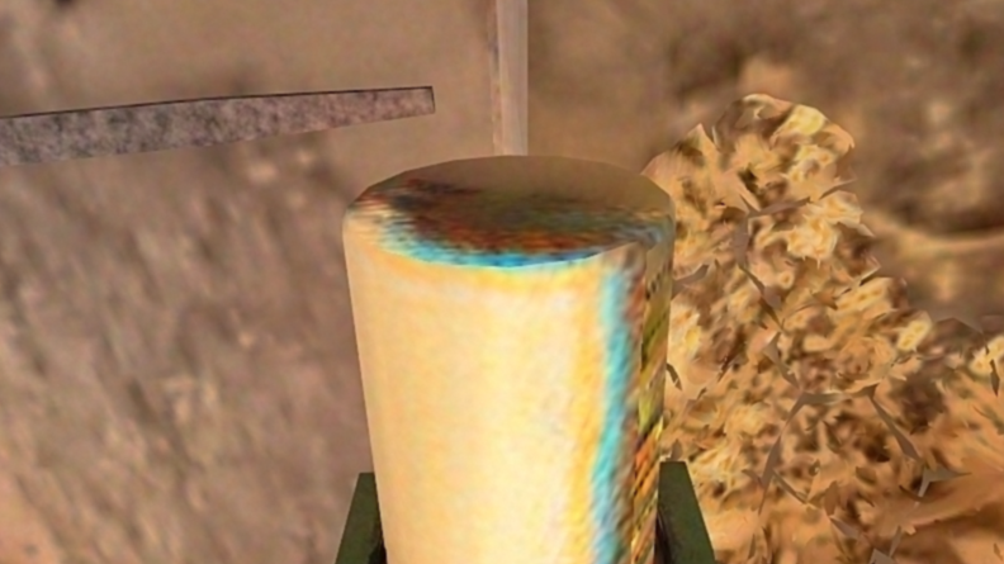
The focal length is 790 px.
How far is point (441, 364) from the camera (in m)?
0.102
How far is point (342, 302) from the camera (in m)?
0.176
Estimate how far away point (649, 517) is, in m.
0.126
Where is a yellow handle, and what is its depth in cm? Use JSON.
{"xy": [552, 327], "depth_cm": 9.9}
